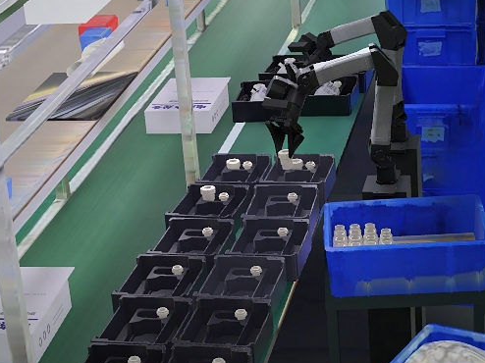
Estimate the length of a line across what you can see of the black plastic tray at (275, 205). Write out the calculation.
True span ≈ 21.4 cm
Endpoints: (250, 203), (320, 210)
Apparent span = √((320 - 250)² + (210 - 203)²) = 70 px
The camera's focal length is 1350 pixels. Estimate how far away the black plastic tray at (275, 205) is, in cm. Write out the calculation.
Distance from the camera = focal length · true span / apparent span = 1350 · 21.4 / 70 = 412.7 cm
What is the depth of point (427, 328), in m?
3.421
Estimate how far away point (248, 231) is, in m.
3.987
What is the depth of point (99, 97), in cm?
357.0
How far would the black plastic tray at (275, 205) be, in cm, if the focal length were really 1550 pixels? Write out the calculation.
Distance from the camera = focal length · true span / apparent span = 1550 · 21.4 / 70 = 473.9 cm
